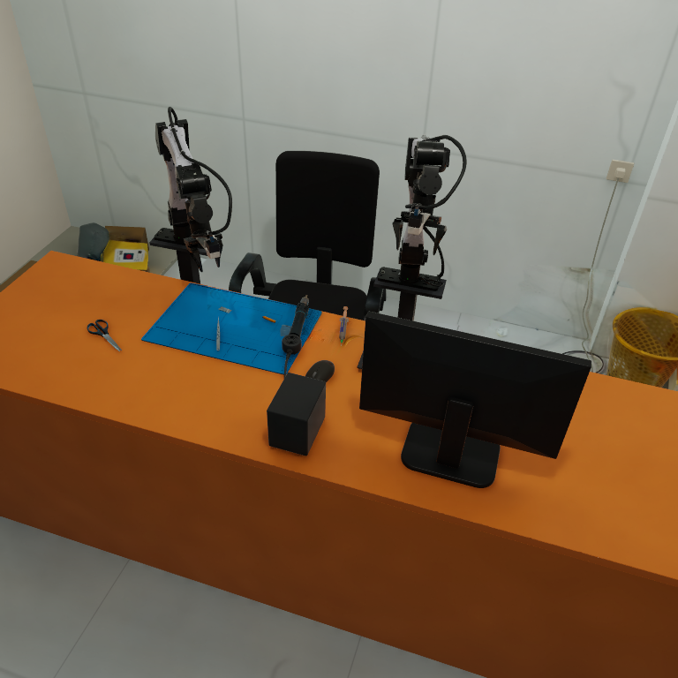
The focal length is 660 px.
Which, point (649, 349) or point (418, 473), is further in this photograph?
point (649, 349)

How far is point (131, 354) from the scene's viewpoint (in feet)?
6.161

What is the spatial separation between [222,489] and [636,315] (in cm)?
193.5

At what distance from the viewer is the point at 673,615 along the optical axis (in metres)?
1.477

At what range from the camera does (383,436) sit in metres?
1.674

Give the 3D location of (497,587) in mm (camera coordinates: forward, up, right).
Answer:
(1621, -608, 387)

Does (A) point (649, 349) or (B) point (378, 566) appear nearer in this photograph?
(B) point (378, 566)

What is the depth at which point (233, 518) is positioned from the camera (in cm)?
180.7

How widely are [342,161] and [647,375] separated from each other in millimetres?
1481

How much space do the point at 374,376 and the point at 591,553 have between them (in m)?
0.607

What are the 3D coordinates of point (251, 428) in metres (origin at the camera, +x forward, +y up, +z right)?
(1.681, -0.227, -0.223)

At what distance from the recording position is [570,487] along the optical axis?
1570 mm

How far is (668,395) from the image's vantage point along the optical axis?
1.815 m

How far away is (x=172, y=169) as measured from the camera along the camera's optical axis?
207.4cm

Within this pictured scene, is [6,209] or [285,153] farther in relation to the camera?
[6,209]

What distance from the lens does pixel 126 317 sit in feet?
6.568

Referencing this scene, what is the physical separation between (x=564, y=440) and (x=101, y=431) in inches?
47.04
